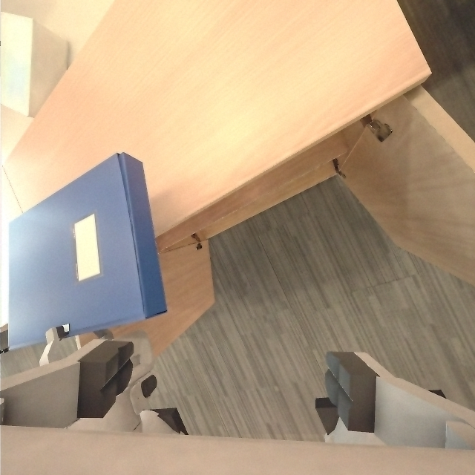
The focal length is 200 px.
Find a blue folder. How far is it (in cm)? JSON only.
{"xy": [59, 263], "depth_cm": 31.1}
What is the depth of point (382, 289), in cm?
105.0
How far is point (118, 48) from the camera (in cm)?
37.6
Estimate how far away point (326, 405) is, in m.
0.315
